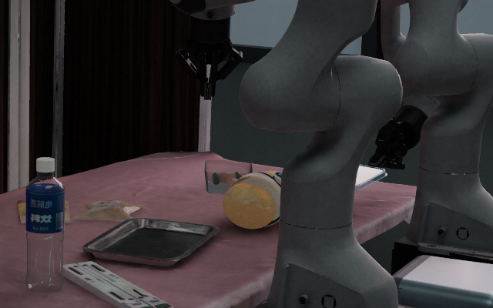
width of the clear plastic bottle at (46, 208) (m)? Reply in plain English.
The real width of the clear plastic bottle at (46, 208) is roughly 0.06 m.
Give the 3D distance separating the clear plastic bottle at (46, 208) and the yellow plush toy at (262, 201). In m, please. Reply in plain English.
The actual distance between the clear plastic bottle at (46, 208) and the yellow plush toy at (262, 201) is close to 0.55 m.
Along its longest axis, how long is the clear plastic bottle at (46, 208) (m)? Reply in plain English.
End to end, the clear plastic bottle at (46, 208) spans about 0.19 m.
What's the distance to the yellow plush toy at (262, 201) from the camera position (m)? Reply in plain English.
Looking through the camera, the yellow plush toy at (262, 201) is about 2.33 m away.
